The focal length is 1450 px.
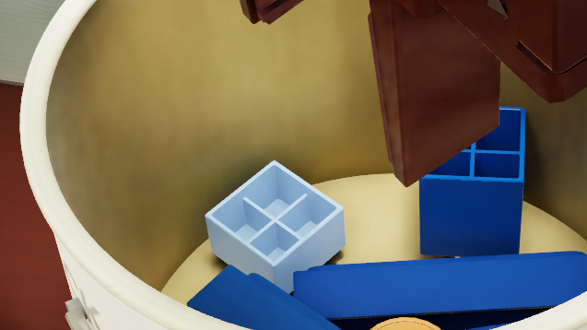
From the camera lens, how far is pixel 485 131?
271mm

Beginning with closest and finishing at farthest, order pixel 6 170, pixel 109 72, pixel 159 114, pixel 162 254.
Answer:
1. pixel 109 72
2. pixel 159 114
3. pixel 162 254
4. pixel 6 170

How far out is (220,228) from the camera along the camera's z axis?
1.494ft

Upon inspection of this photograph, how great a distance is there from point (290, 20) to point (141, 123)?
0.185 ft

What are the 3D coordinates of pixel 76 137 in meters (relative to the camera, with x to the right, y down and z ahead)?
(-0.058, -0.007, 0.387)

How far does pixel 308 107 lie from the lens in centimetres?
46.9

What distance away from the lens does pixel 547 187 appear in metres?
0.47

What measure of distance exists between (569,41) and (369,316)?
0.942 ft

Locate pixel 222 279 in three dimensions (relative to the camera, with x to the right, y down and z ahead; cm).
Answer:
(-2.1, 3.4, 43.0)

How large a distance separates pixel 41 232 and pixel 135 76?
4.61 inches

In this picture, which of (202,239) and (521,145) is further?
(202,239)

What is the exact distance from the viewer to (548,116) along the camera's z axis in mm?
449

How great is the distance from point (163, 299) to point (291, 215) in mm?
160

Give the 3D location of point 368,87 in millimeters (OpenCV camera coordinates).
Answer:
(24, -25, 467)

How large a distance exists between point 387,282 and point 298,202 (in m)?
0.04

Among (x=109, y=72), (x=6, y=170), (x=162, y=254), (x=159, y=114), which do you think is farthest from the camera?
(x=6, y=170)

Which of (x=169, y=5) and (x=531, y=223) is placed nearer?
(x=169, y=5)

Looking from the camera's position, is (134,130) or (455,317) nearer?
(134,130)

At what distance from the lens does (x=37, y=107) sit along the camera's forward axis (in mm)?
351

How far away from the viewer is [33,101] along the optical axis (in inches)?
13.87

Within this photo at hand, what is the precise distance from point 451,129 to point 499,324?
0.593ft

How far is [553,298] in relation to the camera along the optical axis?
0.44 metres

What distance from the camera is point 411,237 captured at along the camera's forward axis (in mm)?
477
